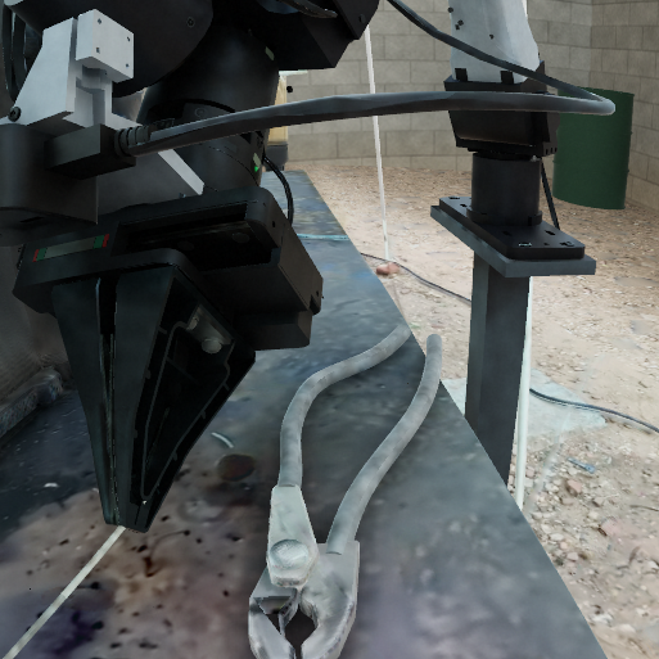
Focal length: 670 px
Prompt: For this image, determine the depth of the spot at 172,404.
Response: Close to 24.4 cm.

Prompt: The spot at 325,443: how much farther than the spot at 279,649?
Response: It's 11.6 cm deeper.

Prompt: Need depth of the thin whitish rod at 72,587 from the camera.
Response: Somewhere near 17.0 cm.

